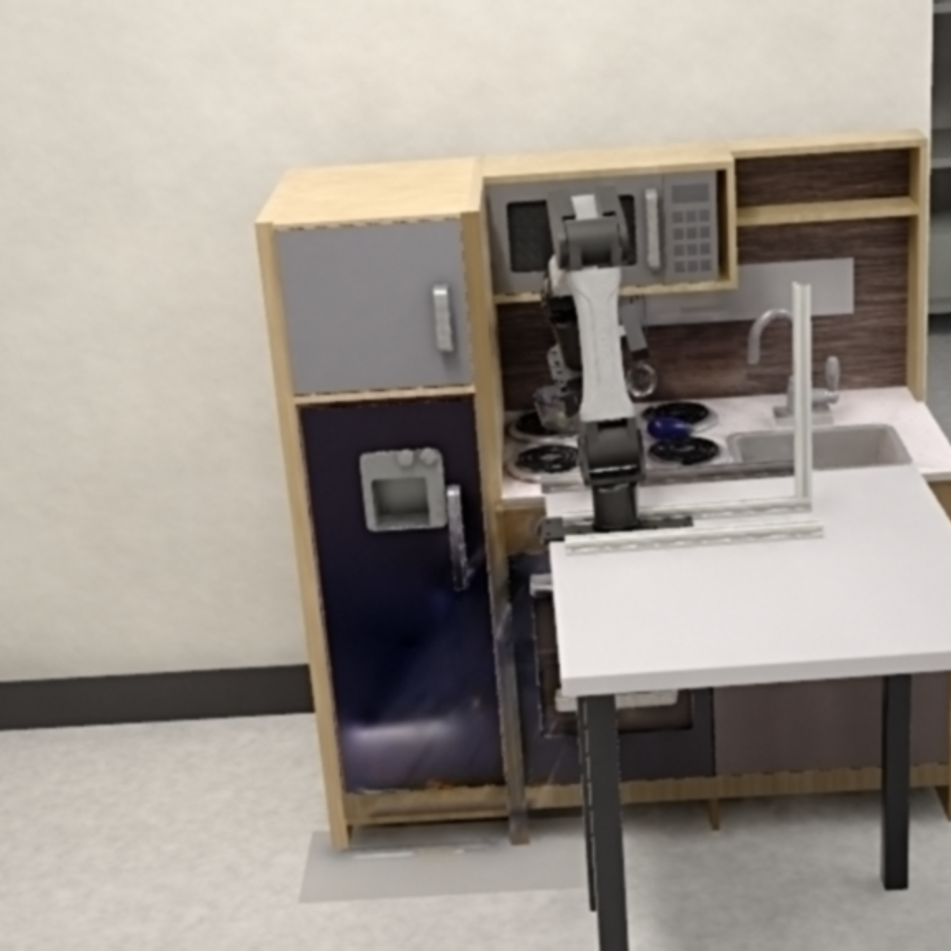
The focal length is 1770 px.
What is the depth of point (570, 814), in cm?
288.3
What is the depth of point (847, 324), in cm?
288.4
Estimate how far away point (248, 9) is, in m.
2.797
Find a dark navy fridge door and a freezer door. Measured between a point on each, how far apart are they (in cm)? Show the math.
Dark navy fridge door: pixel (380, 504), depth ≈ 265.0 cm
Freezer door: pixel (359, 316), depth ≈ 248.8 cm
Offset across the image ≈ 26.8 cm
Depth offset = 265.0 - 248.8 = 16.2 cm
Total distance = √(offset across the image² + depth offset²) = √(26.8² + 16.2²) = 31.3 cm
